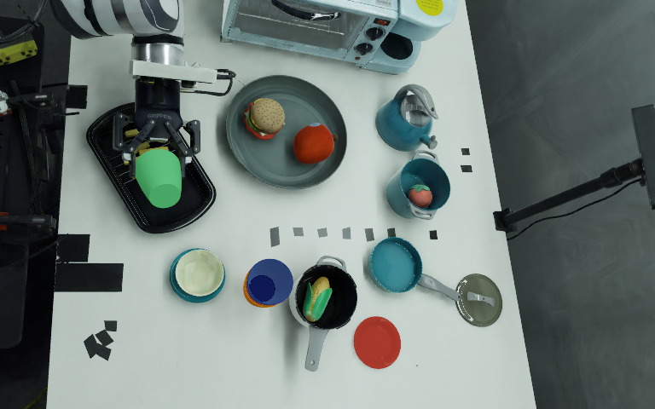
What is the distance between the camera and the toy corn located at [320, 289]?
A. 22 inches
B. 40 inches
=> B
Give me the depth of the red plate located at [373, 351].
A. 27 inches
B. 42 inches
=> B
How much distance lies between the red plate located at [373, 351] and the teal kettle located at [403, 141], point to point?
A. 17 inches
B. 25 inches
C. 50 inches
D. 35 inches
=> A
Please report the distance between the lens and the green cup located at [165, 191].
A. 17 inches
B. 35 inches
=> B
